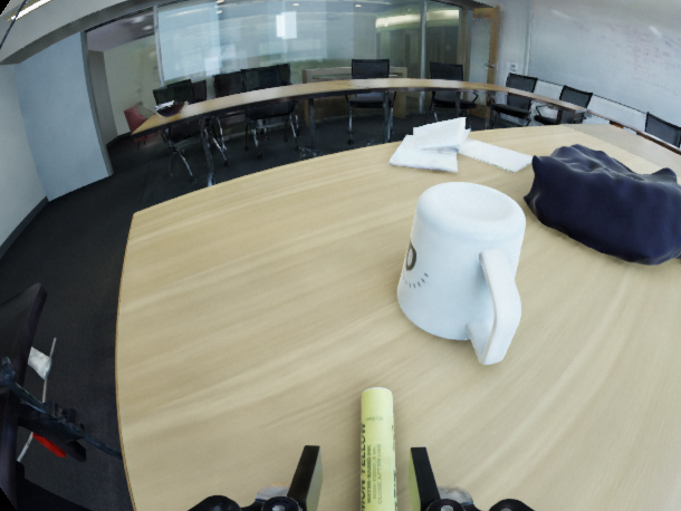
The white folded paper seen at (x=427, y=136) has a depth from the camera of 56 centimetres.
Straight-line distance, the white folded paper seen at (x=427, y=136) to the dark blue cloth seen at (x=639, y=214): 42 centimetres.
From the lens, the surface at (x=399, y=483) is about 13 centimetres away.
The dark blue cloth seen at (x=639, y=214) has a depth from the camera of 23 centimetres.
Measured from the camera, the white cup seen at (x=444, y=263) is 18 centimetres away.
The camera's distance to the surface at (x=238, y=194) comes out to 43 centimetres.
